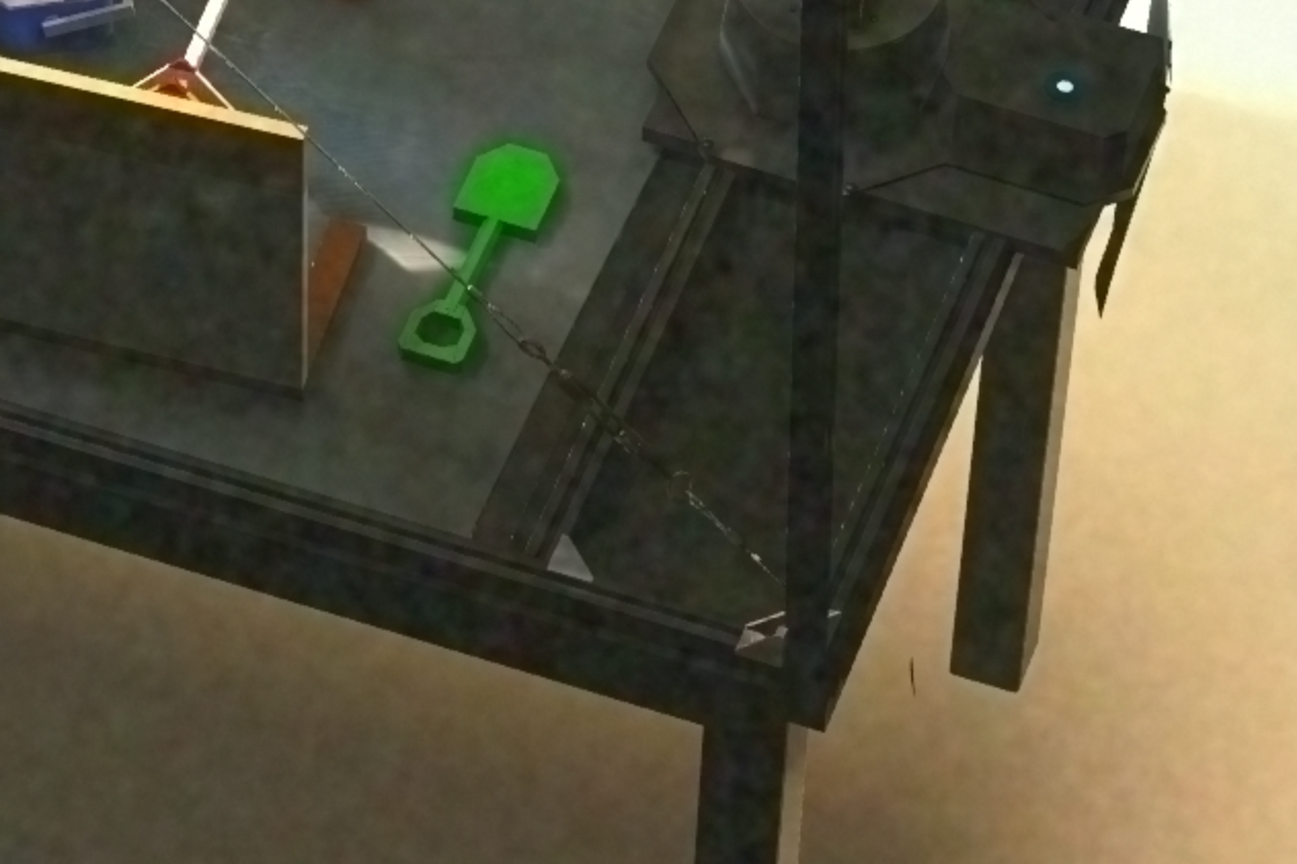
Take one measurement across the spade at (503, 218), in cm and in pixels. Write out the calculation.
True size ≈ 5.4 cm
Edge pixels: (456, 199), (539, 232)
Apparent size = √((539 - 456)² + (232 - 199)²) = 89 px
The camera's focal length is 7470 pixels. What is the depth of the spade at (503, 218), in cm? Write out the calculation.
Depth = focal length · true size / apparent size = 7470 · 5.4 / 89 = 453.2 cm
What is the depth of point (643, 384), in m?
4.29
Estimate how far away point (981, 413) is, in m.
4.91
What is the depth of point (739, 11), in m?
4.38
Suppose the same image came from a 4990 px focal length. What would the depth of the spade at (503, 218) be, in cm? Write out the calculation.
Depth = focal length · true size / apparent size = 4990 · 5.4 / 89 = 302.8 cm
